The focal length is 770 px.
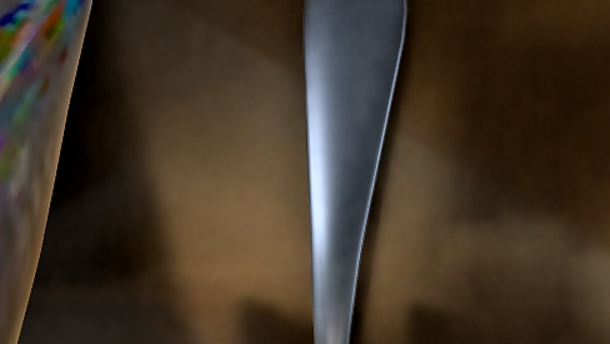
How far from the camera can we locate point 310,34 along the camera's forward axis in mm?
99

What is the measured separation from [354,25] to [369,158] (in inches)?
0.71

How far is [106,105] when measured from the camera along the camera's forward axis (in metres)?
0.114

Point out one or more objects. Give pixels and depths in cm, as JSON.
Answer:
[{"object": "silver metal spoon", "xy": [349, 144], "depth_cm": 10.3}]

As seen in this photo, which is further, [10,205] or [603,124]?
[603,124]

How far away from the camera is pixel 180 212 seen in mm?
125

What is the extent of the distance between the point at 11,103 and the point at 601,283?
0.093 metres

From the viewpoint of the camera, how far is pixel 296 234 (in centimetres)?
12.5

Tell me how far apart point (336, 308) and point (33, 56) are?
56 millimetres

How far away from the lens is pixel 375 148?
0.103 m

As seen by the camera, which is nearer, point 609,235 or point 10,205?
point 10,205

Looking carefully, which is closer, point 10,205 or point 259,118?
point 10,205

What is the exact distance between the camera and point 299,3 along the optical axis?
0.335ft

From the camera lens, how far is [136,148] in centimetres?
11.8

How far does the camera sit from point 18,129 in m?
0.085

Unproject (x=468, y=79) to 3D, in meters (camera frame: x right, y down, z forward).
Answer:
(0.023, -0.013, 0.106)

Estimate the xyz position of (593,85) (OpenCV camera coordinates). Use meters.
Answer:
(0.040, -0.012, 0.104)
